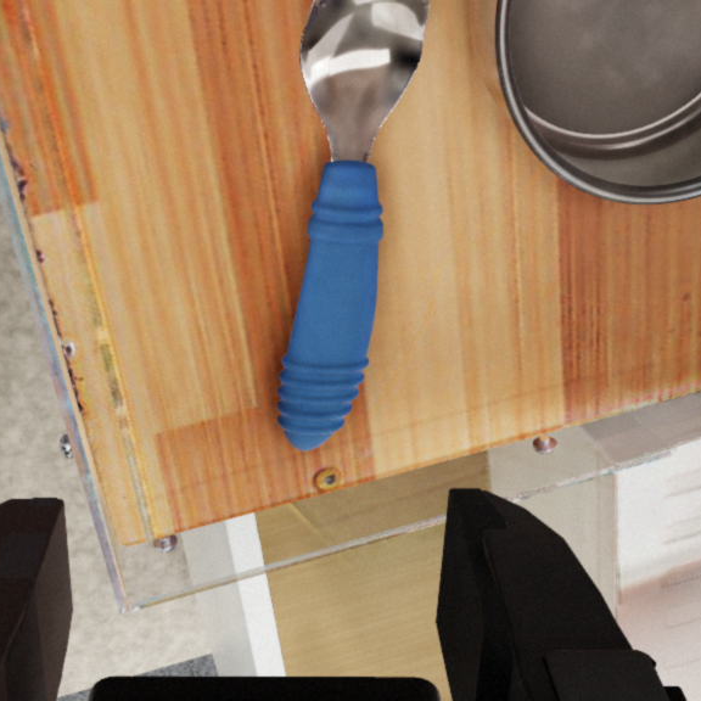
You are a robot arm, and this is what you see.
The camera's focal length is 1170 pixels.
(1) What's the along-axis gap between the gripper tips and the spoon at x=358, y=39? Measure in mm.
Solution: Roughly 158 millimetres.
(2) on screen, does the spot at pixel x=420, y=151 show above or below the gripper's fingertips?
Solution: The spot at pixel x=420, y=151 appears above the gripper's fingertips in the picture.
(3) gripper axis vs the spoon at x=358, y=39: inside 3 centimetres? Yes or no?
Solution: no
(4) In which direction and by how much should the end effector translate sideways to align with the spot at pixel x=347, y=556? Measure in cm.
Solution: Roughly 4.0 centimetres right for the spot at pixel x=347, y=556.
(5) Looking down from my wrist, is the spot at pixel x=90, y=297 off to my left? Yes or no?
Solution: yes
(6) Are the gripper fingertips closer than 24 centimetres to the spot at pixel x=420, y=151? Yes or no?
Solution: yes
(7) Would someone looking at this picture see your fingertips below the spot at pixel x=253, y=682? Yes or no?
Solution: No.
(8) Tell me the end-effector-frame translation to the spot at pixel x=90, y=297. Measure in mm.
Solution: Using the gripper's own axes, the move from the fingertips to the spot at pixel x=90, y=297 is 41 millimetres left, 29 millimetres down and 142 millimetres forward.
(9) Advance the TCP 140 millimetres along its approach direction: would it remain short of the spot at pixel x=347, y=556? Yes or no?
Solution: yes
